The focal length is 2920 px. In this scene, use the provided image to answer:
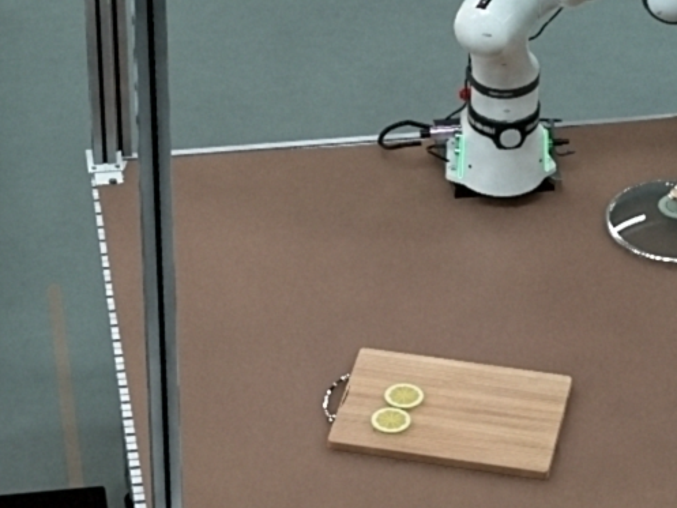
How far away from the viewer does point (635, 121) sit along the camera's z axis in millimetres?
5133

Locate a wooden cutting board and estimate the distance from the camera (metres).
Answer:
(512, 421), 4.407 metres

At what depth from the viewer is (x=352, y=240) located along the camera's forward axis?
190.25 inches

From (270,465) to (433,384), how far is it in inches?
11.91

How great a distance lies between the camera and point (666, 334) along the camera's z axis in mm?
4623

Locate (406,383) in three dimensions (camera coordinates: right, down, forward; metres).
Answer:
(0.105, 0.199, 4.483)

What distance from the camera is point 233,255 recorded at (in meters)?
4.795

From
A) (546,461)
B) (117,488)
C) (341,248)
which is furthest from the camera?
(117,488)

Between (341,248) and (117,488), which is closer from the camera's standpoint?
(341,248)

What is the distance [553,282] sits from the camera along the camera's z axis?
473.7cm

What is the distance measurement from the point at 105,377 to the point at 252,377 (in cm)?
126.5

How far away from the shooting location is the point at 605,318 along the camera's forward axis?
4658 mm

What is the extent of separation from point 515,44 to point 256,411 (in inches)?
29.39

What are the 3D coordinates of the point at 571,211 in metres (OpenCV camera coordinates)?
(0.391, -0.071, 4.905)

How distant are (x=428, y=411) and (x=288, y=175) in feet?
2.345

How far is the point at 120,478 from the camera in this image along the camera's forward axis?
18.017 ft

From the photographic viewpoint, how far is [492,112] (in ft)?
15.796
